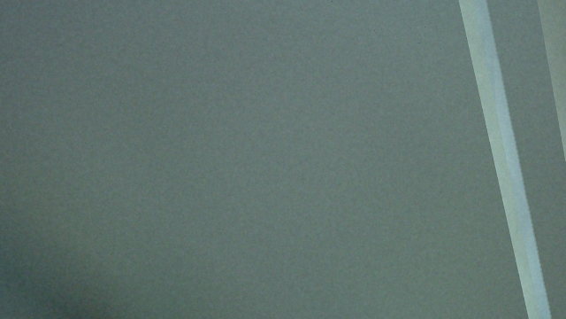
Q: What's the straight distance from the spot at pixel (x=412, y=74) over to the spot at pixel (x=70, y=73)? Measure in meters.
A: 0.125
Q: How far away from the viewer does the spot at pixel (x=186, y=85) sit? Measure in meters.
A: 0.582
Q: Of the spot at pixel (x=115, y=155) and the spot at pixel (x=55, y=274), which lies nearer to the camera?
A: spot at pixel (x=115, y=155)
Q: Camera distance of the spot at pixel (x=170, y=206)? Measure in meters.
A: 0.647
